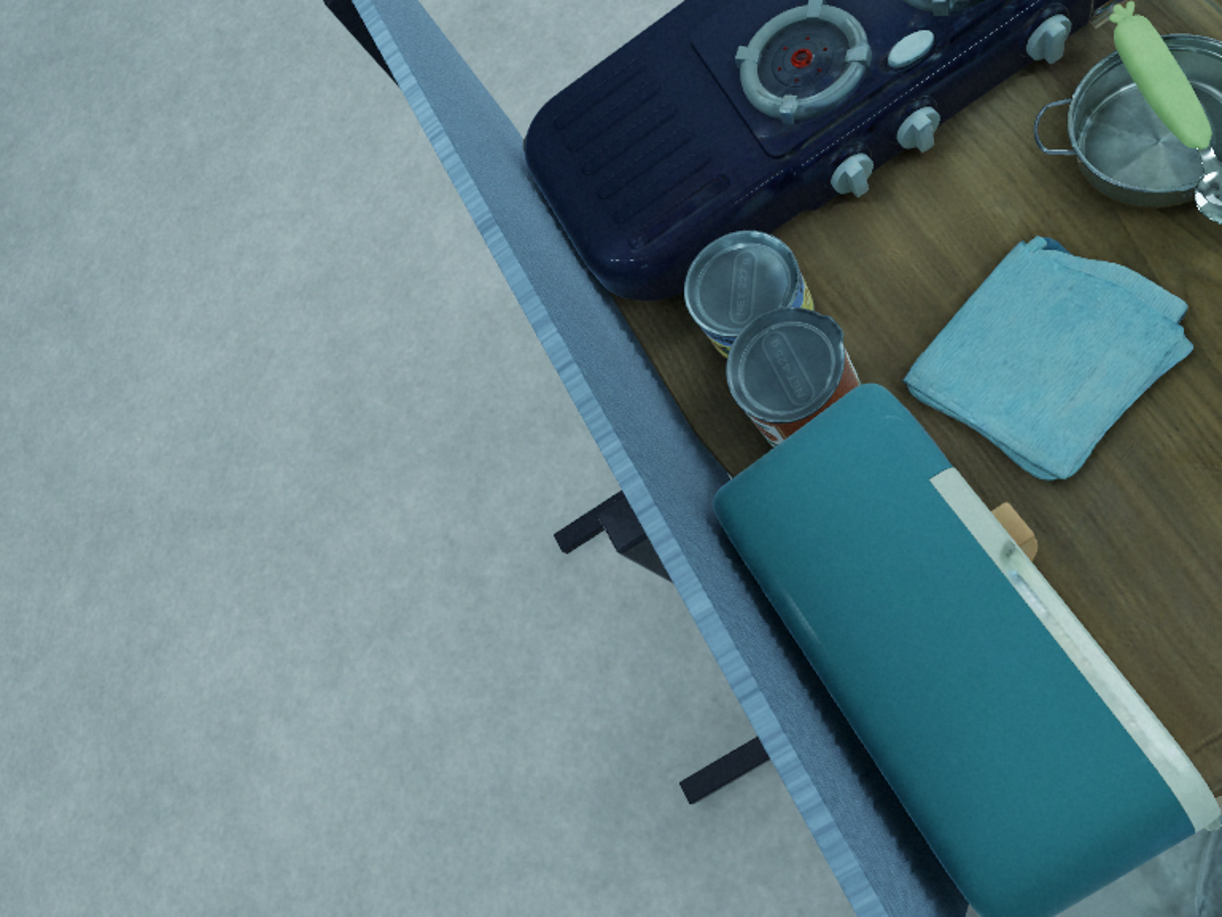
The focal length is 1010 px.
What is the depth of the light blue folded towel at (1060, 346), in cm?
57.8
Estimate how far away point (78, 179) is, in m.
2.008
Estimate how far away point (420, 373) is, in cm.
158.1
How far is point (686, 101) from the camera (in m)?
0.666
